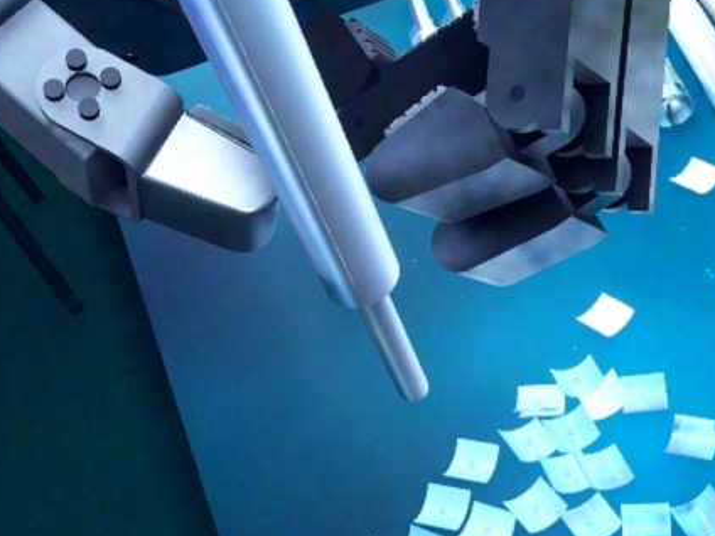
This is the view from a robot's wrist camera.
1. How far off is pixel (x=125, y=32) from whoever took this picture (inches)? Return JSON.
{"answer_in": 13.7}
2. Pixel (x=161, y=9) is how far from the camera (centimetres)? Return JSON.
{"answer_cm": 33.7}
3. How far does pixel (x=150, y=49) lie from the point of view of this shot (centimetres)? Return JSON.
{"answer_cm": 36.1}
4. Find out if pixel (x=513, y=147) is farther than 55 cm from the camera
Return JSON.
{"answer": false}
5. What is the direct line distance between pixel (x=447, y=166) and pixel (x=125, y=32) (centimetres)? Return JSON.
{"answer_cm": 14.6}
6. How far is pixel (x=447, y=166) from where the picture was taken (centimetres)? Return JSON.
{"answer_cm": 23.3}
